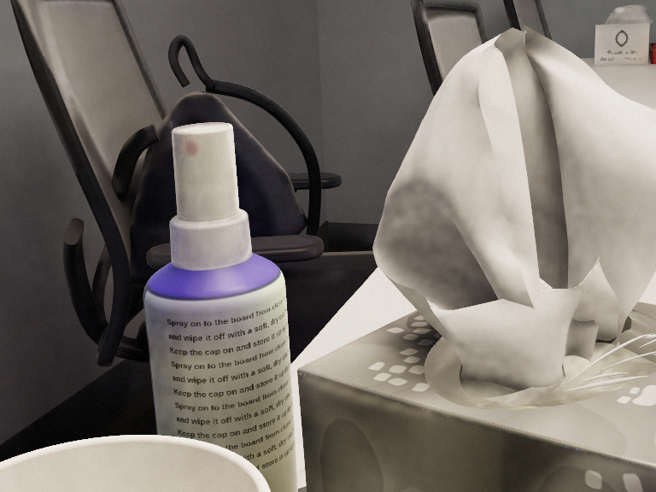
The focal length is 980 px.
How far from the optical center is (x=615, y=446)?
0.756 ft

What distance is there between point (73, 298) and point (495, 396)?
4.709ft

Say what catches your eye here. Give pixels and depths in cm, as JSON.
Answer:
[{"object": "tissue", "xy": [542, 160], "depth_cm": 31.7}]

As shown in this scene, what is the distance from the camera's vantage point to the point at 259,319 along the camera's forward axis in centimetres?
34.4

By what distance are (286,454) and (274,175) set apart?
1230 millimetres

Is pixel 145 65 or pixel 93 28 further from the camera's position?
pixel 145 65

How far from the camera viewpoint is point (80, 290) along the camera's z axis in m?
1.611

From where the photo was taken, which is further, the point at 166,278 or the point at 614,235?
the point at 166,278

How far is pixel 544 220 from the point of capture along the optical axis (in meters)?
0.322

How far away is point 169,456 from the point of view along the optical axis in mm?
281

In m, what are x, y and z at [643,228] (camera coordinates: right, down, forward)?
(0.092, -0.005, 0.284)

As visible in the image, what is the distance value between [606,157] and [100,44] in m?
1.545

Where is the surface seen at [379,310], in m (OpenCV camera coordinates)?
(0.039, 0.049, 0.741)

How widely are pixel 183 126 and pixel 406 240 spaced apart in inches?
3.94

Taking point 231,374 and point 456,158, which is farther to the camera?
point 231,374

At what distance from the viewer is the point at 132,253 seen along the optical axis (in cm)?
158.8

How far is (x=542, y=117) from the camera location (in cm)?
31.6

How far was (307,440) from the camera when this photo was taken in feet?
0.950
